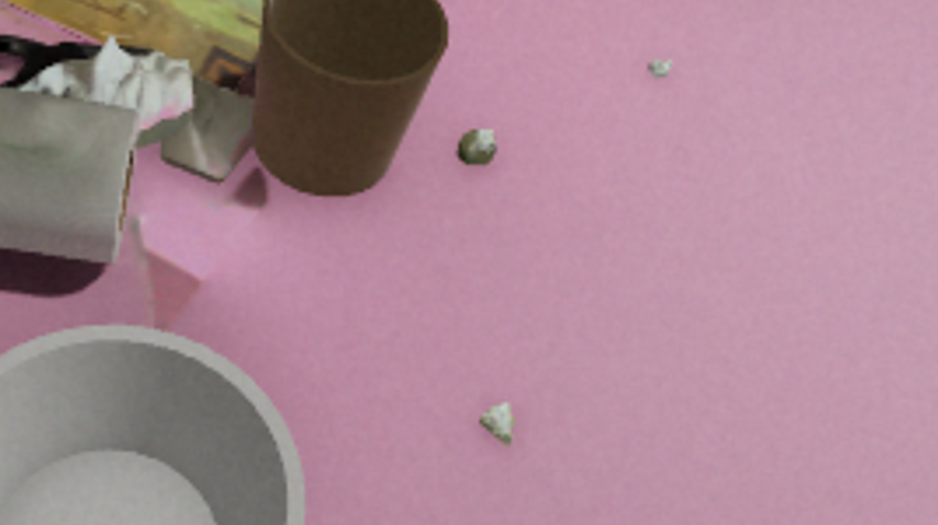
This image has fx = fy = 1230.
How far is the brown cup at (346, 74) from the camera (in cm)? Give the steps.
Actual size ≈ 7.6 cm
Endpoints: (259, 66), (429, 83)
Size in the image = sqrt((429 - 259)^2 + (83 - 66)^2) = 171 px
Depth = focal length * actual size / size in the image = 1230 * 7.6 / 171 = 54.7 cm
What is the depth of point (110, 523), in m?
0.469
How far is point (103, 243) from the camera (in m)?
0.505
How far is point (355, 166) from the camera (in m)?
0.573
